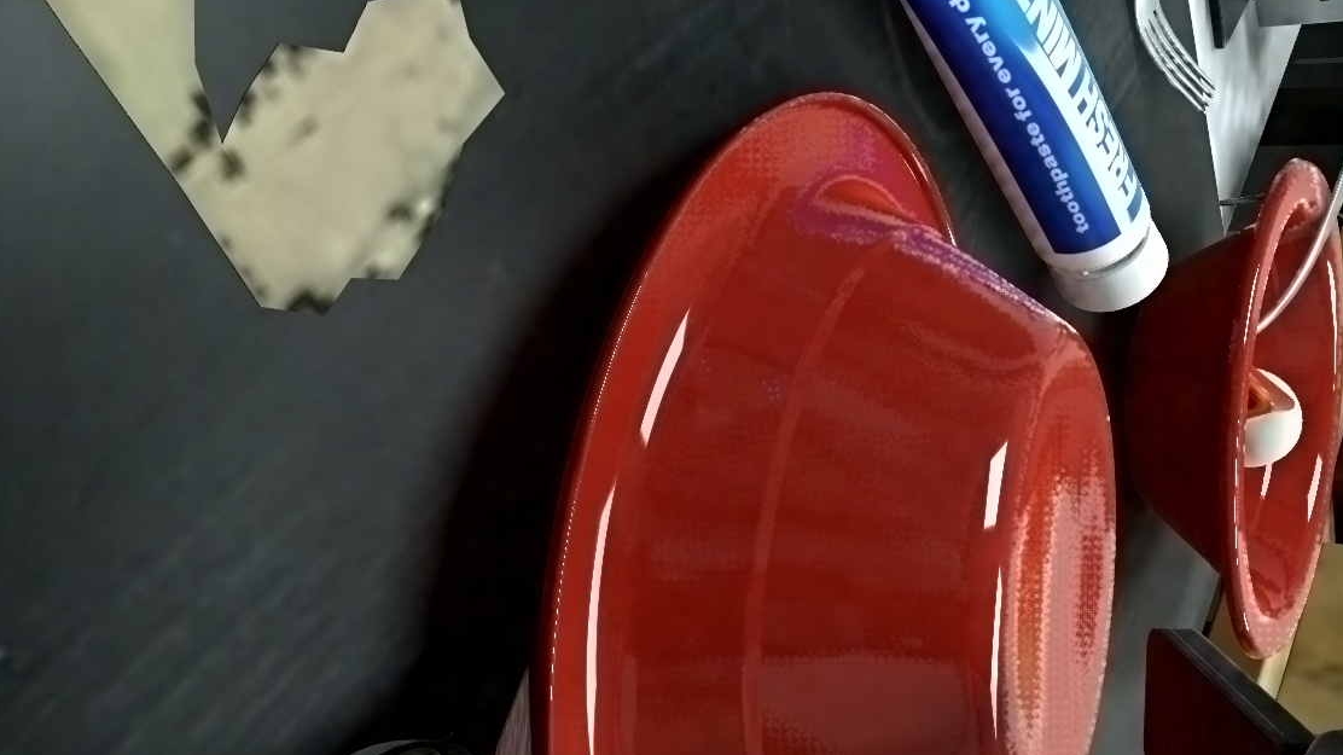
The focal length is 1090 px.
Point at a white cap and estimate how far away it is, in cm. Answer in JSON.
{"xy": [1132, 276], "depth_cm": 30.6}
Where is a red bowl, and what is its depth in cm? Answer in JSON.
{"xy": [766, 547], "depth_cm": 15.9}
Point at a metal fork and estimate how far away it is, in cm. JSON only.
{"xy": [1146, 5], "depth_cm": 38.9}
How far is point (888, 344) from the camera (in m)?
0.175
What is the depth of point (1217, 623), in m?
0.503
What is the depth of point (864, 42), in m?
0.247
